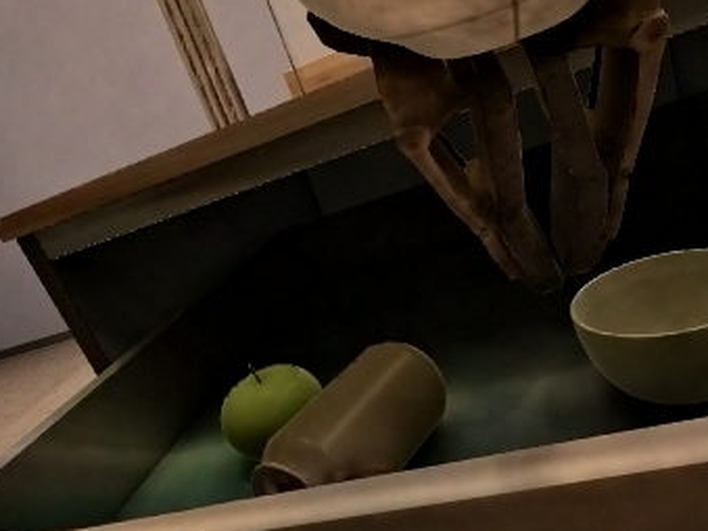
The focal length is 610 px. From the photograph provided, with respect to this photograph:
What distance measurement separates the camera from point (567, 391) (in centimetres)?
36.6

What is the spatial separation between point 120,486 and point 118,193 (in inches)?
8.42

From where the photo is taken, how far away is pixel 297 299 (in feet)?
2.594

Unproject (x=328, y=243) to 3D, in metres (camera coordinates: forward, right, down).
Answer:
(0.795, -0.028, -0.026)

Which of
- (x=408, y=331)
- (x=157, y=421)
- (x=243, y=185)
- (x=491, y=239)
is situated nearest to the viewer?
(x=491, y=239)

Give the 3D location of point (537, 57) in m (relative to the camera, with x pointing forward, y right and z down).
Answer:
(0.152, 0.046, -0.051)

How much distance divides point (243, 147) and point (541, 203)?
418mm

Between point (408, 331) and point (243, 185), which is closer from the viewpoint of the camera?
point (243, 185)

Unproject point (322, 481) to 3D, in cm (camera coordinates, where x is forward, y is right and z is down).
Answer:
(29.3, -1.4, 10.7)

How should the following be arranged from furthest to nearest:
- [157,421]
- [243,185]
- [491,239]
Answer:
[157,421], [243,185], [491,239]

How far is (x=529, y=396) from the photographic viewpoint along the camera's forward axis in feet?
1.238

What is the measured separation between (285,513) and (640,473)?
11.0cm

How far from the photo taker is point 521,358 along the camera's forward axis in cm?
42.7

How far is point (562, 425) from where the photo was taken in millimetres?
336

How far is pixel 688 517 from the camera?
15.3 centimetres

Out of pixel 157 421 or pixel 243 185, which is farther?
pixel 157 421

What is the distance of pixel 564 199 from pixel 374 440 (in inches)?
6.81

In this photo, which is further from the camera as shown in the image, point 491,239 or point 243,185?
point 243,185

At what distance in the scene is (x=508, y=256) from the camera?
0.200 meters

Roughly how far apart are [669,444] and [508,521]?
4.9 centimetres

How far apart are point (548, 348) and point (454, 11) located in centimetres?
33.7

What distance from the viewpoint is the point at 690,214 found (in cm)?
55.9

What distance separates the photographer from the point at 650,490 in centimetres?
15.3
